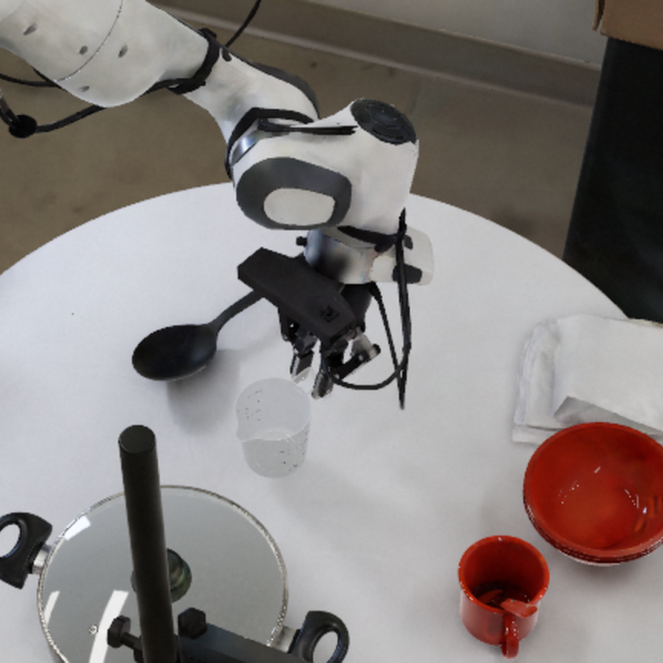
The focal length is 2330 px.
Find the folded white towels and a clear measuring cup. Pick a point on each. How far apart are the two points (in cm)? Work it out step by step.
Folded white towels: pixel (651, 381), depth ≈ 252.6 cm
Clear measuring cup: pixel (278, 439), depth ≈ 241.9 cm
Difference across the image ≈ 41.2 cm
Depth difference = 252.6 − 241.9 = 10.7 cm
Straight-line distance = √(difference across the image² + depth difference²) = √(41.2² + 10.7²) = 42.6 cm
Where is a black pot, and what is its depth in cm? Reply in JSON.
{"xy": [29, 537], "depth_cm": 235.6}
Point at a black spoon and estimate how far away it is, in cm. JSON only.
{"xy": [188, 350], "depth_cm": 261.8}
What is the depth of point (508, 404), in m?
2.56
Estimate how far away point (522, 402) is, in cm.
254.8
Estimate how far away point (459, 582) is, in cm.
233.5
